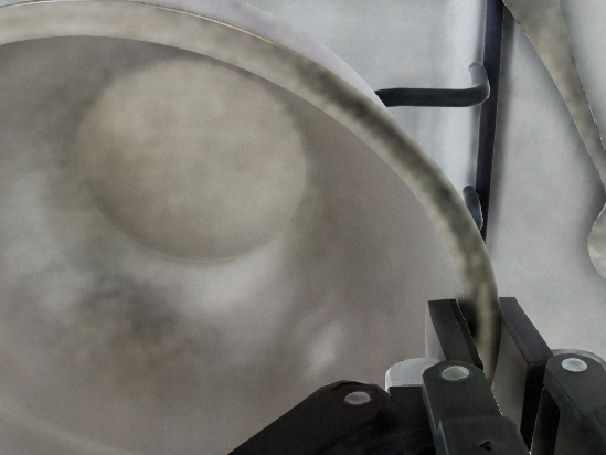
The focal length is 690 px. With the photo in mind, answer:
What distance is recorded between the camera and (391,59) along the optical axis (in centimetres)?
27.7

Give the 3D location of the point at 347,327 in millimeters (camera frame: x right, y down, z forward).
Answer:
(15, 34, 234)

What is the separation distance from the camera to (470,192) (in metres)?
0.281

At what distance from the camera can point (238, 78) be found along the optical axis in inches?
8.42

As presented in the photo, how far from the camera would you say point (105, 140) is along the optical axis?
229 millimetres

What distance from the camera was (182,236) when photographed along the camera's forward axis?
0.824 ft

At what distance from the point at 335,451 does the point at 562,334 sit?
0.846 feet

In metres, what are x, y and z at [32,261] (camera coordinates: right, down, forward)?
(-0.098, 0.011, 0.237)

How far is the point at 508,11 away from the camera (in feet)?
0.791

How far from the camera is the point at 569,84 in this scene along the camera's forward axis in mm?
245

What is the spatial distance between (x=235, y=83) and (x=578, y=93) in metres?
0.130

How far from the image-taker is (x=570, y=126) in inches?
10.38

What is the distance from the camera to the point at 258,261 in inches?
10.00

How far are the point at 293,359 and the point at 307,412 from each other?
0.439 ft

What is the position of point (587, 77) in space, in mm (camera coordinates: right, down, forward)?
(111, -60, 251)
